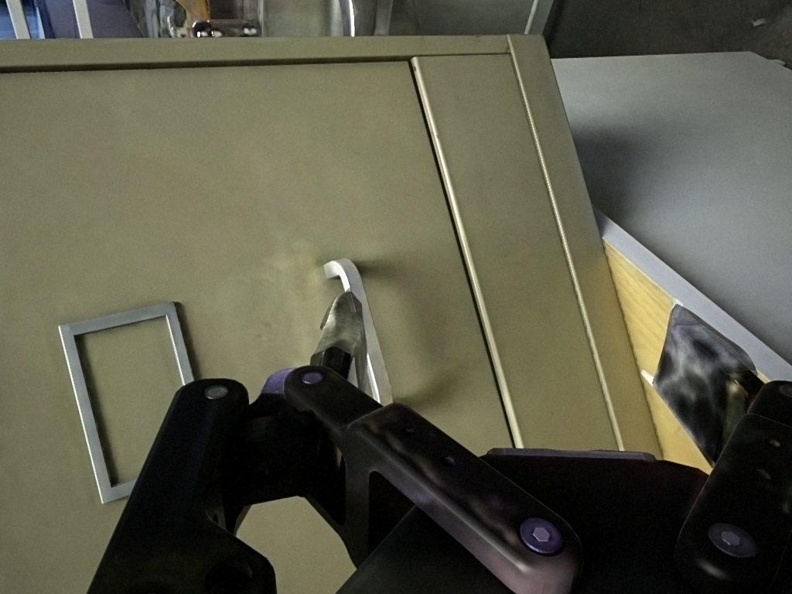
[INFO] gripper-closest of the point at (x=132, y=387) and the point at (x=503, y=160): point at (x=132, y=387)
[INFO] the point at (x=448, y=326) camera distance (mm): 363
[INFO] the point at (x=448, y=326) in-plane end effector correction (mm): left by 1, then down by 87
